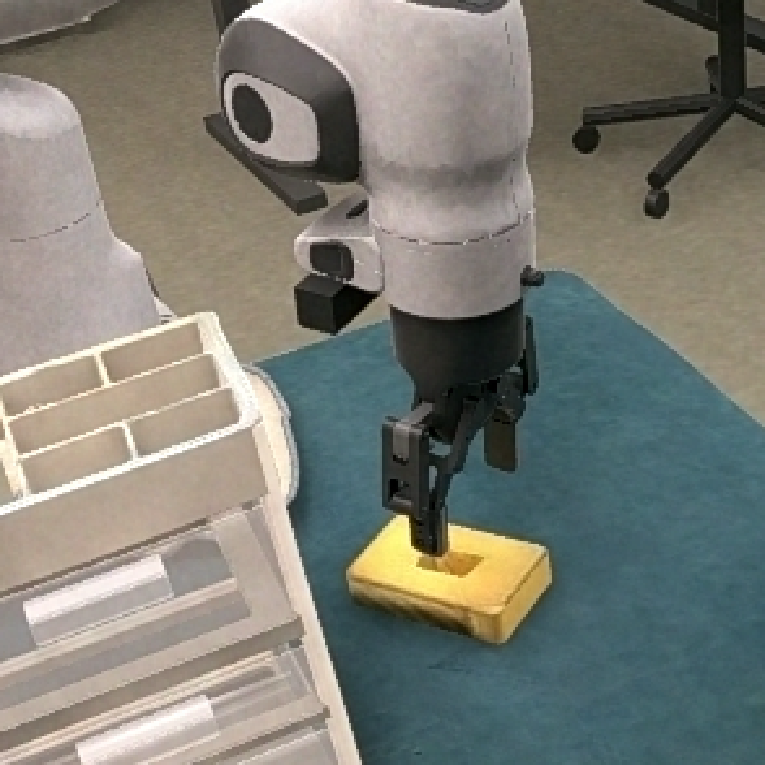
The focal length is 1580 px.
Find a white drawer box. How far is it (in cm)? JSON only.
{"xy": [37, 641], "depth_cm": 73.7}
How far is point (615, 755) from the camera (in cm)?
88.0
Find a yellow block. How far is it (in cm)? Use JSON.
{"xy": [472, 581], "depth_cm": 98.5}
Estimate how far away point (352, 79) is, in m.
0.788
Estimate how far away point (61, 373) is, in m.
0.831
